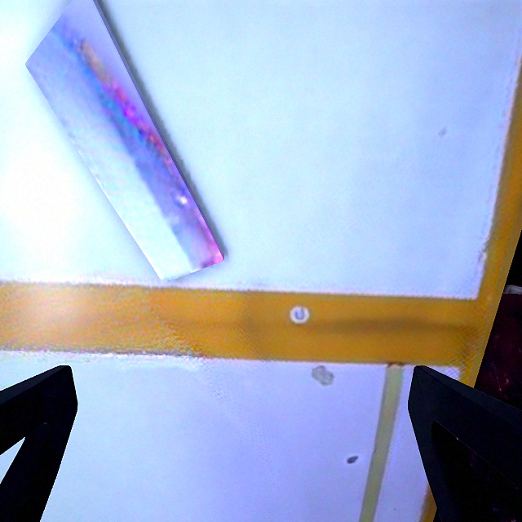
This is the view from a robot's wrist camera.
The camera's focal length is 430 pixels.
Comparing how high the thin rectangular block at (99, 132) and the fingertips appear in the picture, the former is higher.
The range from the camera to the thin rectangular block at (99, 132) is 230 mm.
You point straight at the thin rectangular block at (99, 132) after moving 79 mm to the left and 50 mm up.
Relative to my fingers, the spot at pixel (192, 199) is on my left.
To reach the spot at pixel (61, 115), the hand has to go left.
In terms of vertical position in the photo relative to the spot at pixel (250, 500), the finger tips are further up.
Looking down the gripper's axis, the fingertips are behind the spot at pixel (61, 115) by 147 mm.
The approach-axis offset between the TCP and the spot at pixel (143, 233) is 149 mm.
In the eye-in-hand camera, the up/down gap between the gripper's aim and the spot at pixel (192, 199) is 13 mm up.
